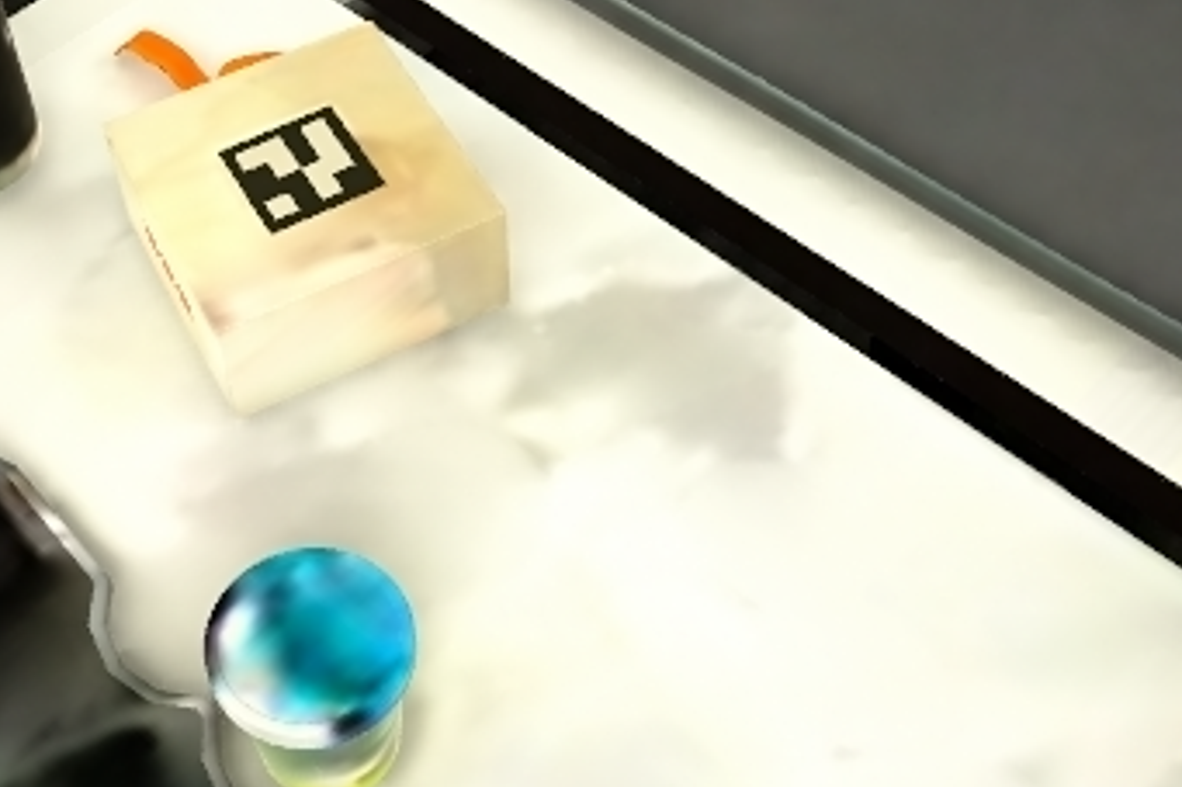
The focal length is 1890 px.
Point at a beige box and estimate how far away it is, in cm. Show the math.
Position in the image: (320, 272)
Opposite edges: (160, 276), (460, 147)
Span in pixels = sqrt((460 - 160)^2 + (276 - 147)^2) = 327 px
Actual span ≈ 14.0 cm
Distance = focal length * actual span / span in pixels = 1890 * 14.0 / 327 = 80.9 cm
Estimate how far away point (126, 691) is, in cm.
70.8
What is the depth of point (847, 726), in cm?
68.9
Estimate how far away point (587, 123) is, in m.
0.885
